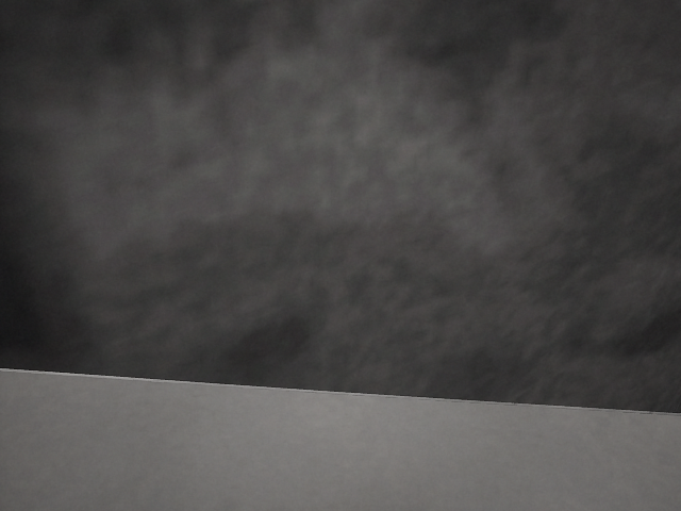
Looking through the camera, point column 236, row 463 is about 249 mm away.
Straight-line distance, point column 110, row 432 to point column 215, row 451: 42 mm.
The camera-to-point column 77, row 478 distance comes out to 241 mm.
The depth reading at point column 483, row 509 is 237 mm.
